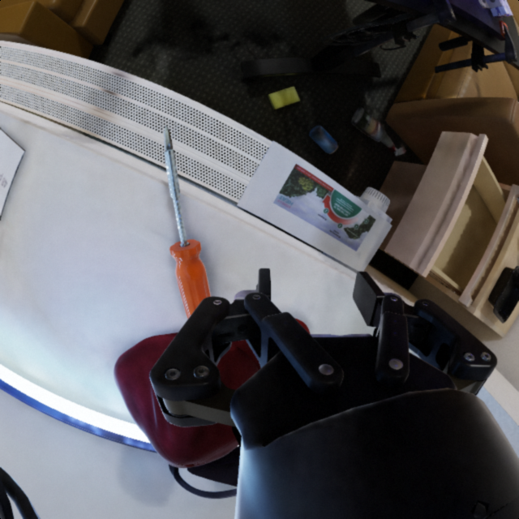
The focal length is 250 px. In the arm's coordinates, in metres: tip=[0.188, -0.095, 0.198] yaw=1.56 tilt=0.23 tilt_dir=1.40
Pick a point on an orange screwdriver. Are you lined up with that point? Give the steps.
Orange screwdriver: pixel (187, 254)
Spot straight below the gripper: (252, 204)
Error right in the picture: about -0.088 m
Error up in the picture: about -0.003 m
Picture right, in the arm's axes = (cos(yaw), sin(yaw)) = (cos(1.56), sin(1.56)) = (0.011, 1.000)
Picture up, in the arm's axes = (-sin(yaw), cos(yaw)) = (-1.000, 0.011)
Move = error right * picture right + error up * picture up = -0.088 * (0.011, 1.000) + (-0.003) * (-1.000, 0.011) = (0.002, -0.088) m
Target = tip + move = (0.188, -0.095) + (0.002, -0.088) = (0.190, -0.183) m
Distance to move = sqrt(0.002^2 + (-0.088)^2) = 0.088 m
Lined up (within 0.02 m)? 0.088 >= 0.02, so no
